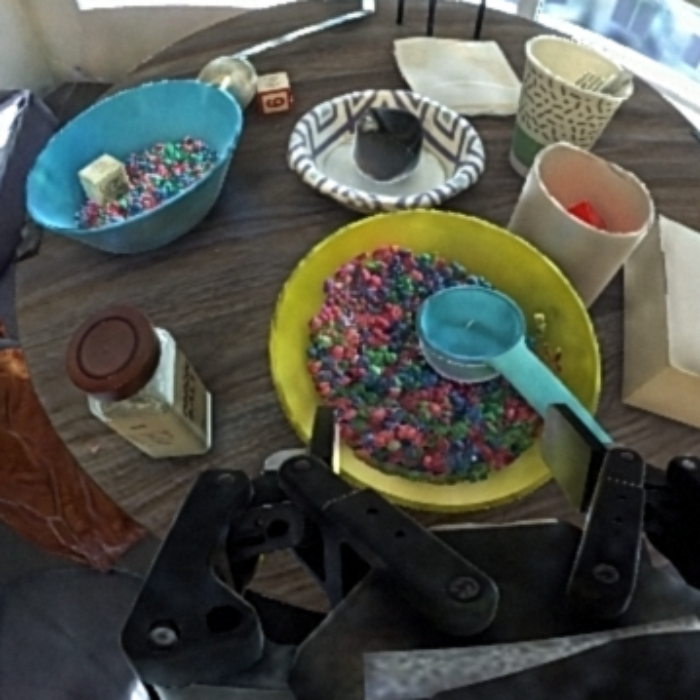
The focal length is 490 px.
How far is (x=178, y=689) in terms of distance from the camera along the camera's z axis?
6.3 cm

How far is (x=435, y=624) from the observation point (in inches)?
2.68

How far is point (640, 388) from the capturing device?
10.97 inches

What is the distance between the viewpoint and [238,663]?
66 mm

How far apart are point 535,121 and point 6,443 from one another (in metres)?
0.805

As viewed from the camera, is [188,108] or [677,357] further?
[188,108]

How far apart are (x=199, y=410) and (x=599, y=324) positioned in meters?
0.281

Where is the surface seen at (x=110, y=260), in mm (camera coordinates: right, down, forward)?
(-190, -76, 355)

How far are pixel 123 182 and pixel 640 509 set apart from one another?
1.346 feet

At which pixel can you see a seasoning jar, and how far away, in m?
(153, 414), 0.218 m

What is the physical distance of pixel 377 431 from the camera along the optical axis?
0.255 m

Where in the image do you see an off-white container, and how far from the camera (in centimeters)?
(570,248), 25.7 centimeters

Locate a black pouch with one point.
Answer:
[392, 149]

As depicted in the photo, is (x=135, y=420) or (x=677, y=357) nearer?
(x=135, y=420)

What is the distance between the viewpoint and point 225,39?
1.699 feet

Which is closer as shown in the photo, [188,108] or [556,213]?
[556,213]

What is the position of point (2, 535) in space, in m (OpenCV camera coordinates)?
(-0.736, 0.356, 0.792)

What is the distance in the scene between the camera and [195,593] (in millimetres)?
74

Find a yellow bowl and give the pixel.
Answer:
[494, 244]

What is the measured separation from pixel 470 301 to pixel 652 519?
194 millimetres

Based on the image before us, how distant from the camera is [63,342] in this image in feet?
1.056
